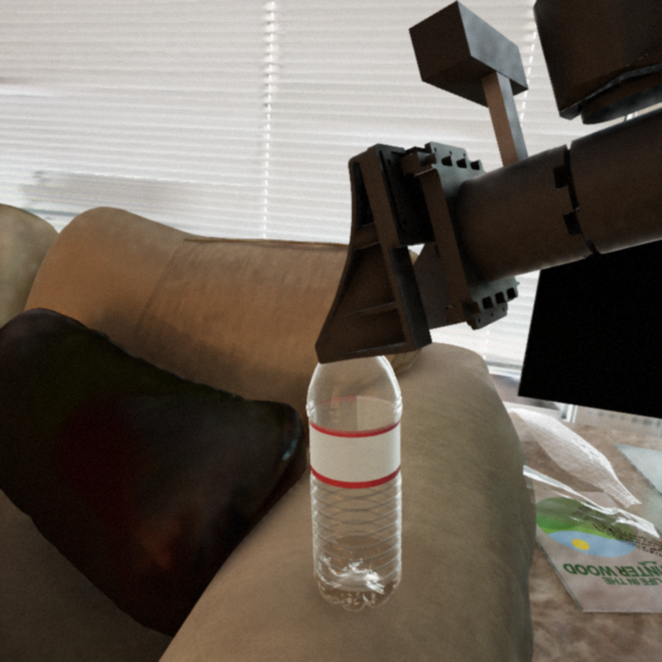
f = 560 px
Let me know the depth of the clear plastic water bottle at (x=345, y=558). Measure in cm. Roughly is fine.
38 centimeters

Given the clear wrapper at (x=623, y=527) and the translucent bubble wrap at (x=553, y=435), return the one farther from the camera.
The translucent bubble wrap

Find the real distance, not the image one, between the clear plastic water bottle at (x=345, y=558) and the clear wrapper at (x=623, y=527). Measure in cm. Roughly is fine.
45 centimeters

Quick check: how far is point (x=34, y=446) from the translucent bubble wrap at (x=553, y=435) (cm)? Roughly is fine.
75 centimeters

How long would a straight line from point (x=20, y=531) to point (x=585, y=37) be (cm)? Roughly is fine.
92 centimeters

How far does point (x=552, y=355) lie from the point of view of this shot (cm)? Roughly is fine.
86 centimeters

